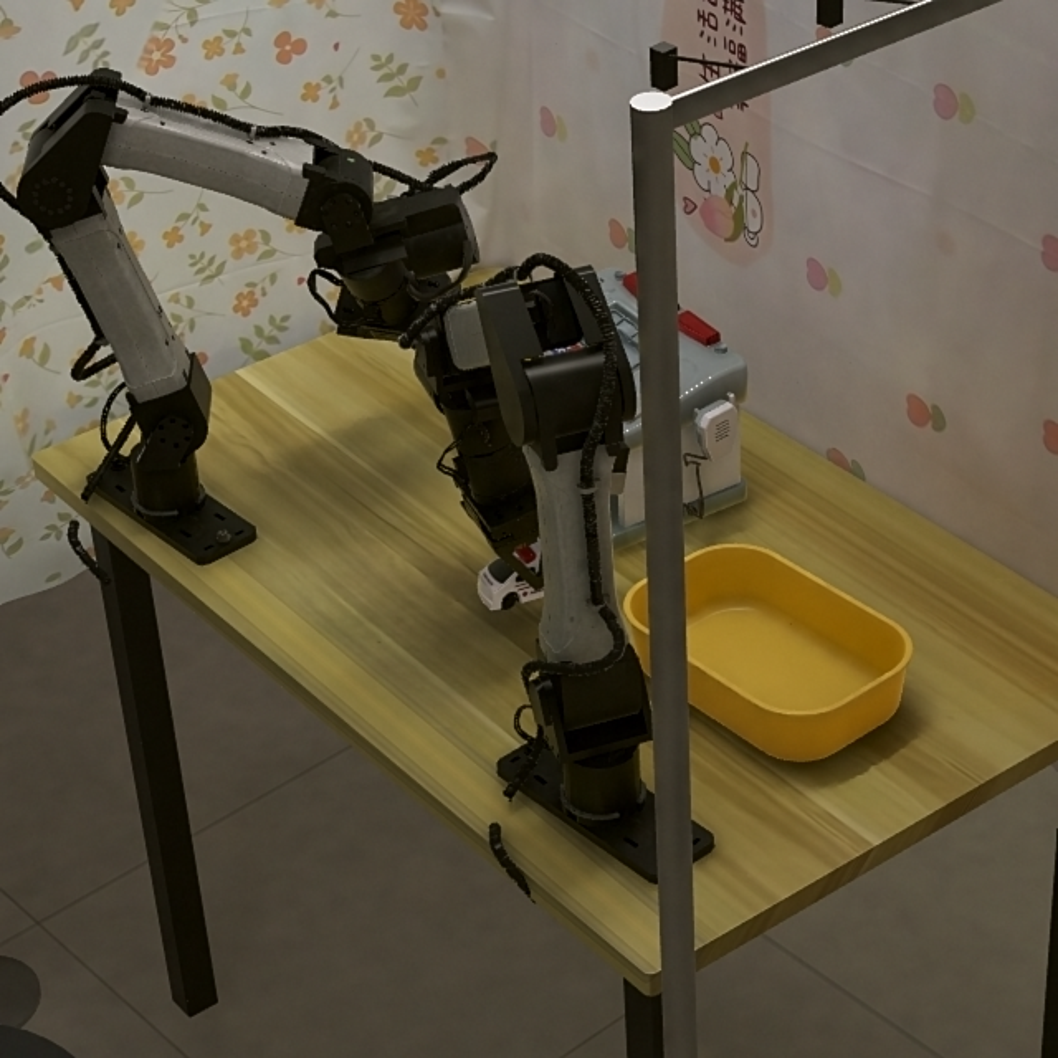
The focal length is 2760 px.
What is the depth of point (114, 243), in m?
2.470
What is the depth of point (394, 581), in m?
2.541
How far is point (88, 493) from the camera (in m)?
2.664
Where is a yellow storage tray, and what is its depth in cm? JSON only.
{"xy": [776, 676], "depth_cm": 238.8}
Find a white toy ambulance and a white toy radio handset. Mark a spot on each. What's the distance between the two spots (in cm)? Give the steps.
White toy ambulance: at (498, 576), depth ≈ 243.4 cm
White toy radio handset: at (716, 422), depth ≈ 250.4 cm
Difference across the image ≈ 24.1 cm
Depth difference = 250.4 - 243.4 = 7.0 cm
Straight-line distance = √(difference across the image² + depth difference²) = √(24.1² + 7.0²) = 25.1 cm
